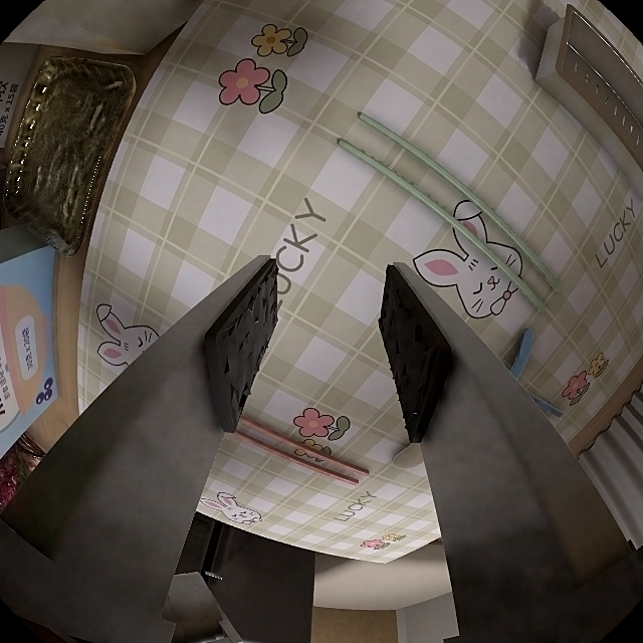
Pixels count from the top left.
The image puts the green chopstick at (459, 228) at a depth of 7.4 inches.
The distance of the blue spoon at (526, 333) from the green chopstick at (459, 228) is about 4.8 inches.
Comparing the glass container at (47, 172) with the utensil tray at (543, 76), the object at greater depth is the glass container.
From the lens, pixel (141, 586) is about 0.7 inches away.
Of the blue spoon at (526, 333) and the pink chopstick at (255, 426), the camera is closer to the blue spoon.
From the camera's viewpoint, the farther of pixel (287, 273) and pixel (339, 525) is pixel (339, 525).
Measured in 3D, the distance from the pink chopstick at (255, 426) to the utensil tray at (543, 76) is 16.0 inches.
